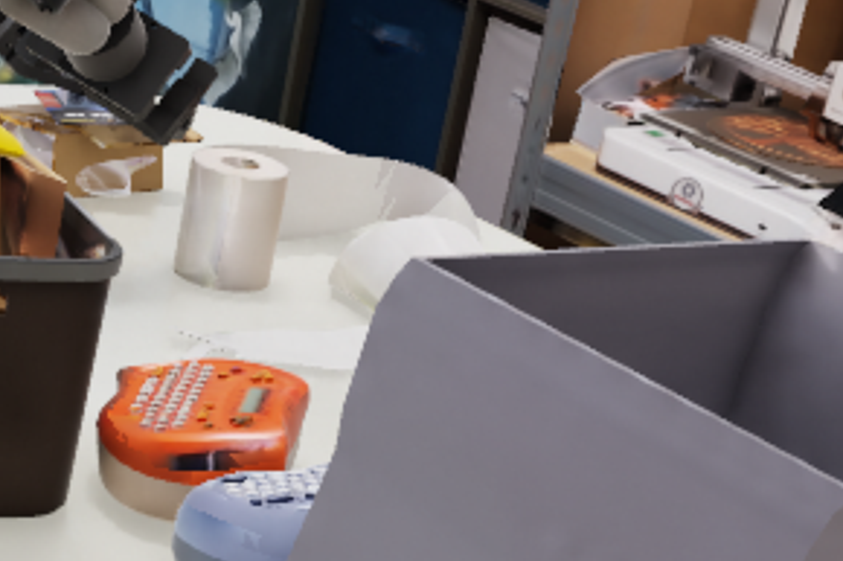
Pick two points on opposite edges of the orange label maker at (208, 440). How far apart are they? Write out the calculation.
True span ≈ 11.9 cm
Edge pixels: (96, 440), (299, 440)
Apparent span = 299 - 96 = 203 px
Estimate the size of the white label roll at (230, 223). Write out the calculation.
True span ≈ 10.5 cm
Edge pixels: (219, 290), (242, 151)
Apparent span = √((242 - 219)² + (290 - 151)²) = 141 px
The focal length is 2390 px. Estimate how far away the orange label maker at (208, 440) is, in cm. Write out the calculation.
Distance from the camera = focal length · true span / apparent span = 2390 · 11.9 / 203 = 140.1 cm
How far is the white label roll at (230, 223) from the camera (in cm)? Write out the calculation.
Distance from the camera = focal length · true span / apparent span = 2390 · 10.5 / 141 = 178.0 cm
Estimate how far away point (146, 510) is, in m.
1.35
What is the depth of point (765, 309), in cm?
127.9
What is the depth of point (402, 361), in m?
1.12
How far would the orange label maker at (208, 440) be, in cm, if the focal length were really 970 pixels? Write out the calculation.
Distance from the camera = focal length · true span / apparent span = 970 · 11.9 / 203 = 56.9 cm
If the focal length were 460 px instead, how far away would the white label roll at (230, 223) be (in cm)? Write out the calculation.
Distance from the camera = focal length · true span / apparent span = 460 · 10.5 / 141 = 34.3 cm
